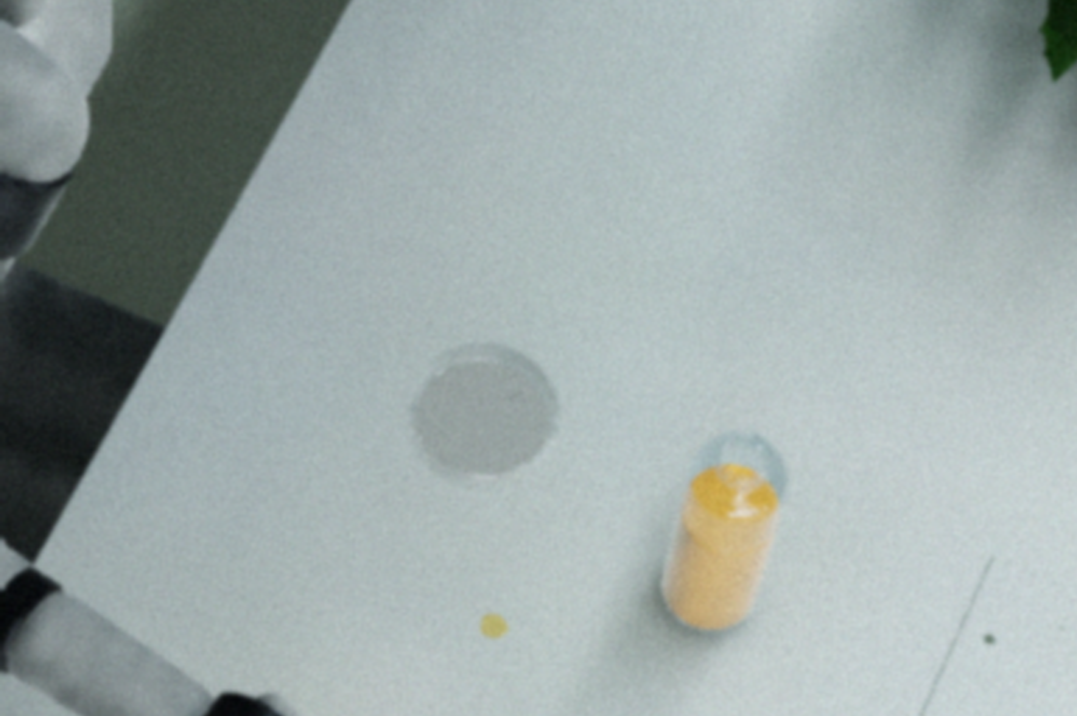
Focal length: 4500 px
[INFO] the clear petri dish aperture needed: 0.3 ft
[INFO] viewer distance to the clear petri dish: 10.0 ft
